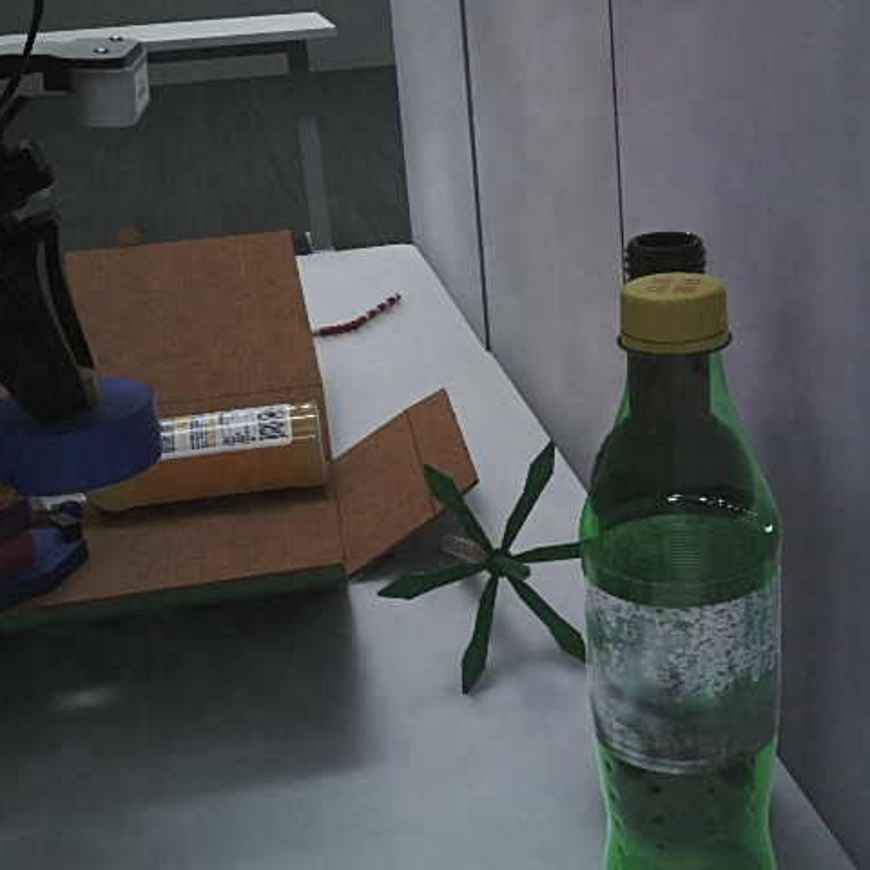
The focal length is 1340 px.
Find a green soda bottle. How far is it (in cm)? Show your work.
Location: (676, 626)
Edge pixels: (584, 600), (781, 600)
Size in the image = 781 − 584 = 197 px
Actual size ≈ 6.0 cm
Depth = focal length × actual size / size in the image = 1340 × 6.0 / 197 = 40.8 cm
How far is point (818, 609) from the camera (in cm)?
51.7
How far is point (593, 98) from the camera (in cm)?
67.4
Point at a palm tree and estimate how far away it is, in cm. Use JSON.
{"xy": [446, 497], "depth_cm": 63.0}
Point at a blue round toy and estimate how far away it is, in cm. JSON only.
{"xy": [80, 463], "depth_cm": 54.8}
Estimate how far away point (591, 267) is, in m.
0.734
